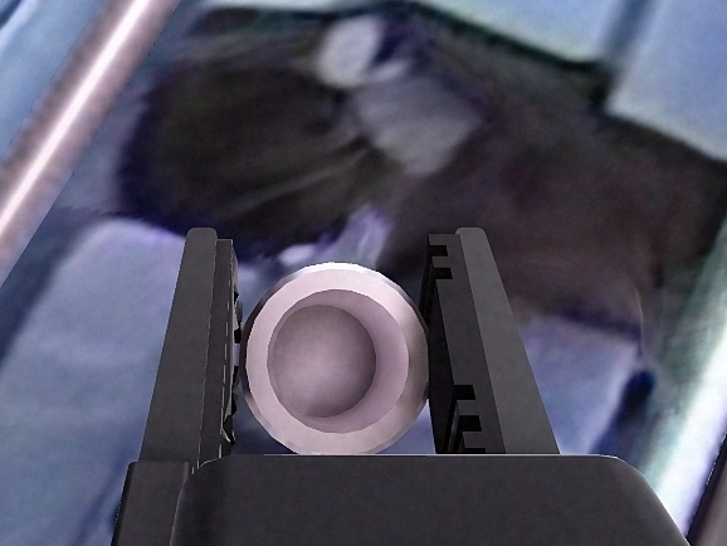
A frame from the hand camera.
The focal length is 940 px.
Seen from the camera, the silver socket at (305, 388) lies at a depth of 14.0 centimeters.
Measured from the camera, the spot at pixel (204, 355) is 10.4 centimeters away.
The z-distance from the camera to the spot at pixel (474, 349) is 10.7 centimeters.
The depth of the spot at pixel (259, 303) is 12.0 centimeters.
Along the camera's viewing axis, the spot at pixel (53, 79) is 21.0 centimeters out.
